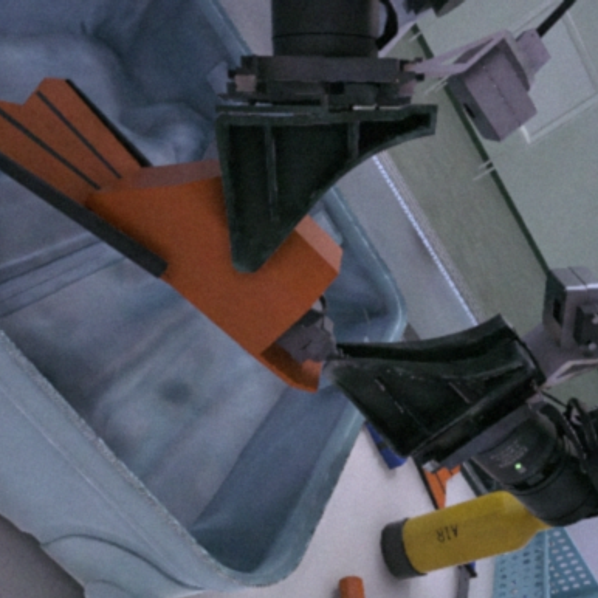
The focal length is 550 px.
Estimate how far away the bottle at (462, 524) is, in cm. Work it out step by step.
Physical size ≈ 5.9 cm
Endpoints: (457, 503), (473, 562)
Apparent size = √((473 - 457)² + (562 - 503)²) = 61 px
Depth = focal length × physical size / apparent size = 550 × 5.9 / 61 = 53.2 cm
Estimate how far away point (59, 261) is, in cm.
39.2
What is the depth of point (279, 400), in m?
0.535
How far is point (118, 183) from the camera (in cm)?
30.8
